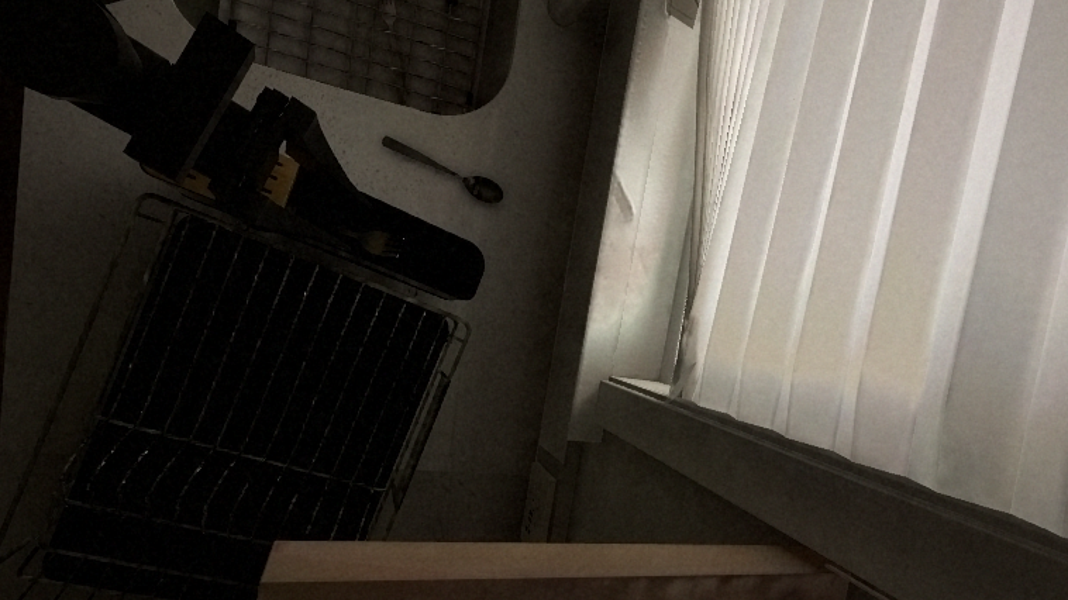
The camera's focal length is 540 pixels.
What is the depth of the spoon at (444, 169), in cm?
67.4
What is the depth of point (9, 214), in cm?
125.0
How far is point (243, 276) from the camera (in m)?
0.605
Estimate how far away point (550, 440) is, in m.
0.777
